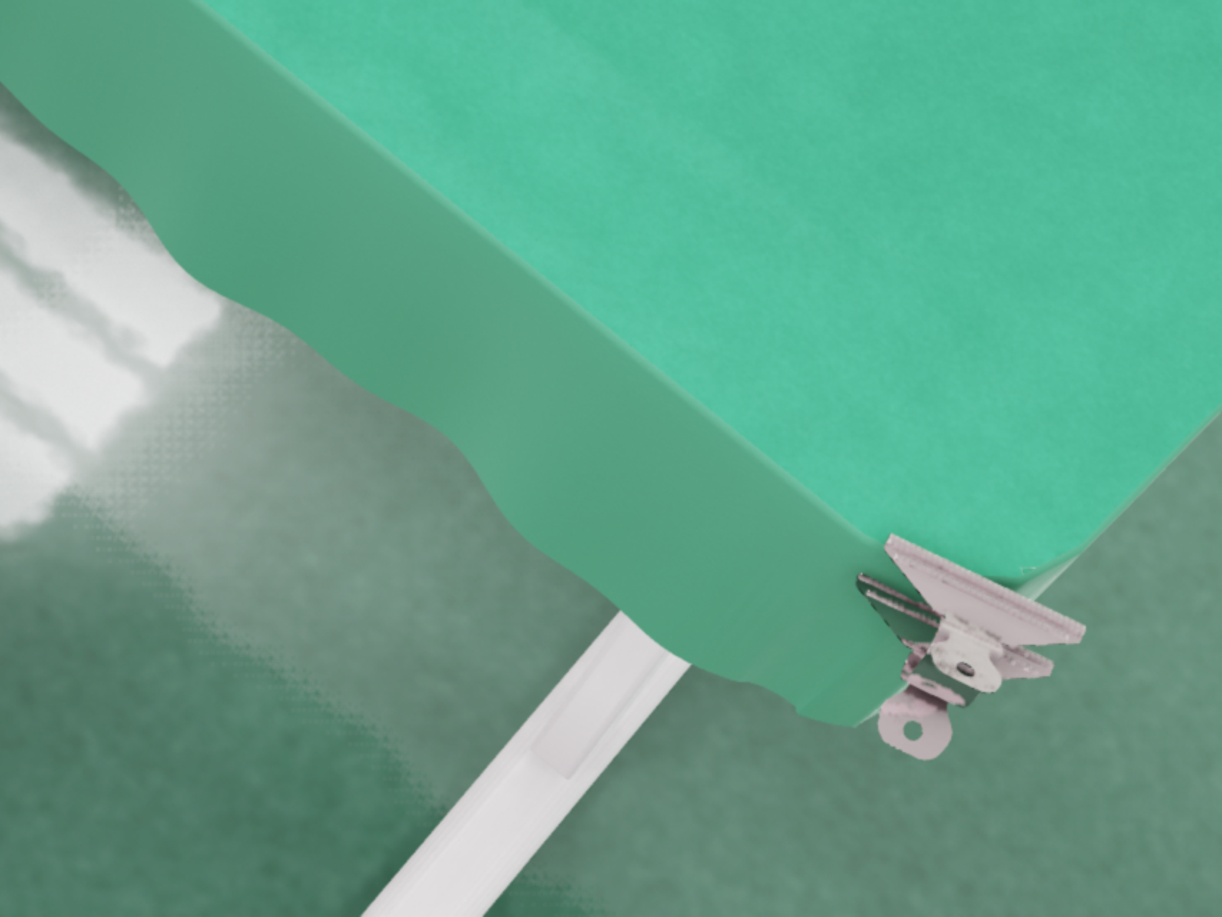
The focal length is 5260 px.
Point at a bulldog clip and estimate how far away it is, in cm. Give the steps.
Position in the image: (967, 641)
Edges: (901, 750), (983, 577)
Size in pixels = sqrt((983 - 901)^2 + (750 - 577)^2) = 191 px
Physical size: about 7.5 cm
Distance from the camera = focal length * physical size / size in pixels = 5260 * 7.5 / 191 = 206.5 cm
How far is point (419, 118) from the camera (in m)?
2.057
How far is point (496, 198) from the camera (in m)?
2.050
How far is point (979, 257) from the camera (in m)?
2.111
